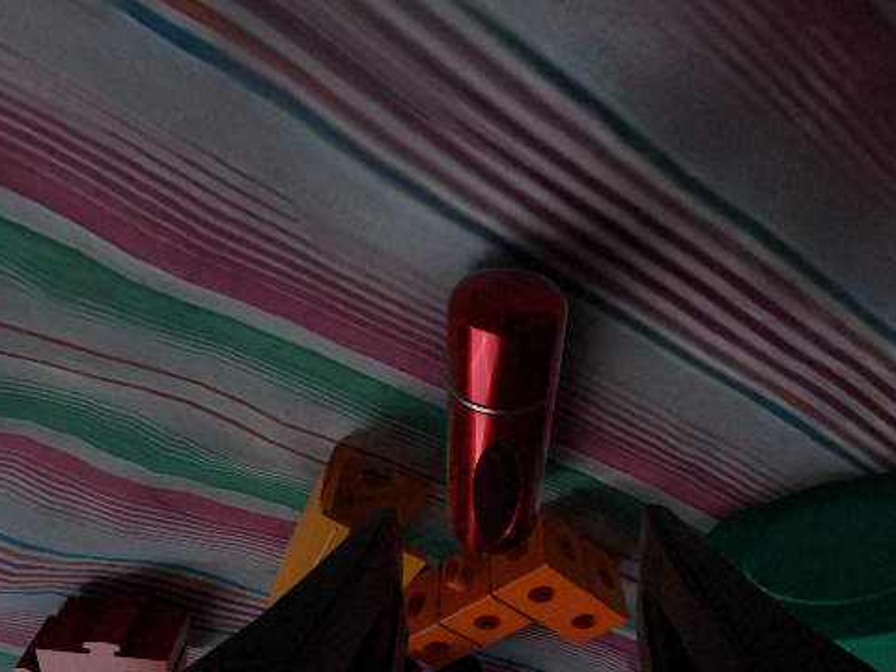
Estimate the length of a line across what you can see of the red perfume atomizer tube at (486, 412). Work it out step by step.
Physical size ≈ 2.3 cm
Endpoints: (446, 412), (552, 412)
Apparent size = 552 − 446 = 106 px
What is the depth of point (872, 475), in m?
0.158
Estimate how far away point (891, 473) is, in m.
0.157
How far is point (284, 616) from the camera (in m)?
0.062
